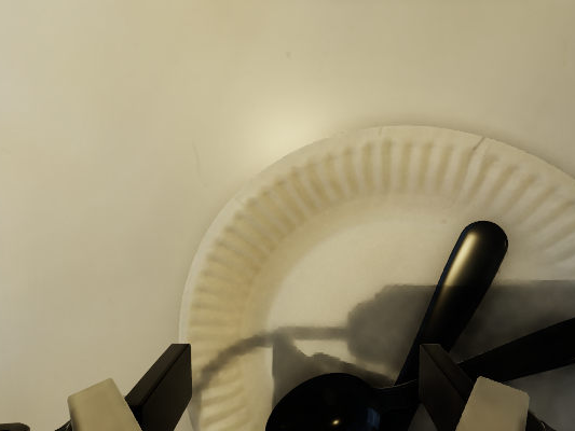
Question: Checking: how far is the surface at x=508, y=82 from the surface at x=241, y=325 (mm)?
Answer: 182

Question: The surface at x=15, y=46 nearer to the lens than the surface at x=508, y=82?
Answer: nope

Question: From where this photo was taken, how far away is the surface at x=3, y=314 (mm)?
Answer: 240

Question: How far from the camera would you say the surface at x=327, y=321 is (mm)?
Answer: 170

Question: Depth of the surface at x=342, y=3 from the viewer (mm)?
Answer: 173

Question: Tell me if the surface at x=241, y=325 is nearer to the camera than 300 millimetres.
Answer: yep

Question: Depth estimate for the surface at x=516, y=41, please. (in mm)
Answer: 148

